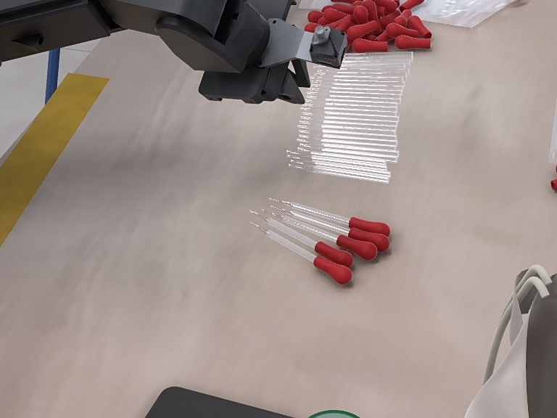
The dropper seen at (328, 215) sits 1.11 m from the camera.
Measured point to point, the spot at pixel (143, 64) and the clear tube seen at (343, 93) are 0.23 m apart.
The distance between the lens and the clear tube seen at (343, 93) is 1.27 m.
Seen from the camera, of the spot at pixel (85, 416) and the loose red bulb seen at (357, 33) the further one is the loose red bulb seen at (357, 33).
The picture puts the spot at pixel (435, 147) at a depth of 1.20 m.
